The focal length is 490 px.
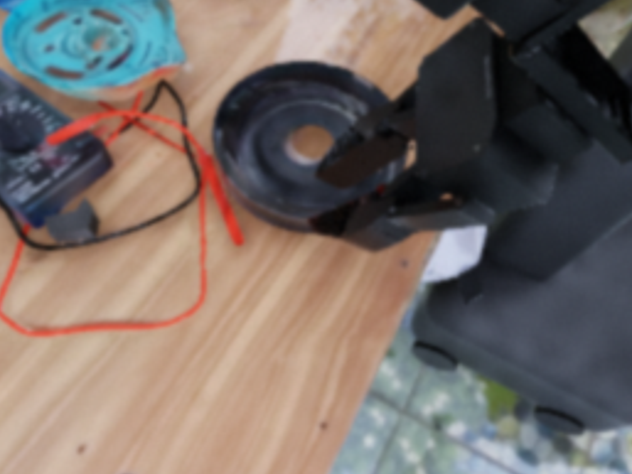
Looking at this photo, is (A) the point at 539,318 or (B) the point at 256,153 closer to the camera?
(B) the point at 256,153

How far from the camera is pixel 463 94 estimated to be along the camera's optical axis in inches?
8.84

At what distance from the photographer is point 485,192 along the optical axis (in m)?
0.231

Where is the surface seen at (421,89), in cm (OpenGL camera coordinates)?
(5.7, 7.6, -25.2)

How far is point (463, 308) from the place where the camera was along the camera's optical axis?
0.834 metres

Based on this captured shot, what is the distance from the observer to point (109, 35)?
0.443 m

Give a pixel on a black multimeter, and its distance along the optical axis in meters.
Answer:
[1, 109], 0.395 meters

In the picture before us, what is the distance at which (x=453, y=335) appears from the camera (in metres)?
0.858

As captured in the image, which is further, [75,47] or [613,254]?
[613,254]

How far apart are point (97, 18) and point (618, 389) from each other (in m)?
0.899

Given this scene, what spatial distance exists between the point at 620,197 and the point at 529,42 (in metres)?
0.550

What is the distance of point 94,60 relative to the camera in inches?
16.74

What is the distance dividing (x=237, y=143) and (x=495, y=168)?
9.55 inches

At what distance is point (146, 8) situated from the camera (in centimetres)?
46.1

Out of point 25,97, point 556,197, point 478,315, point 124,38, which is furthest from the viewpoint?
point 478,315

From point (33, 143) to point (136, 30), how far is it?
14.0 centimetres

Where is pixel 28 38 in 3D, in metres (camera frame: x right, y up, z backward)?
(-0.230, 0.161, -0.436)

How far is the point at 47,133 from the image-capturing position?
1.266ft

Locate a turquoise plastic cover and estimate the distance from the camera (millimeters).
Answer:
(136, 25), 451 millimeters
